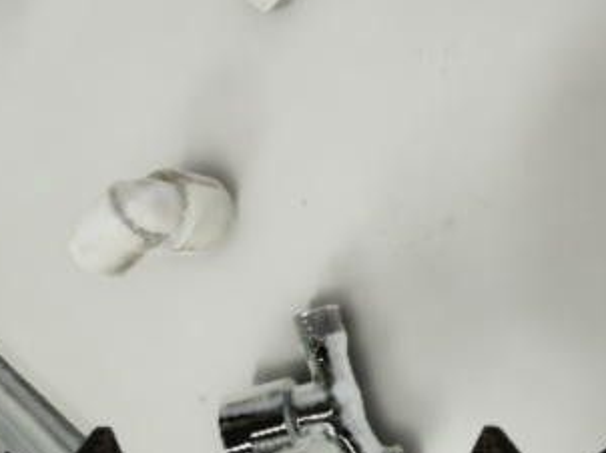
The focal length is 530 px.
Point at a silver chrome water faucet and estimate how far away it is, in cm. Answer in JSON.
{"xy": [263, 419], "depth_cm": 20.4}
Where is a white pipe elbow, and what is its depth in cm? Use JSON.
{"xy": [175, 203], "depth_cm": 22.2}
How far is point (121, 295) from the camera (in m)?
0.279
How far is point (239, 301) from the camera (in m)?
0.247
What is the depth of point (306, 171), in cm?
23.7
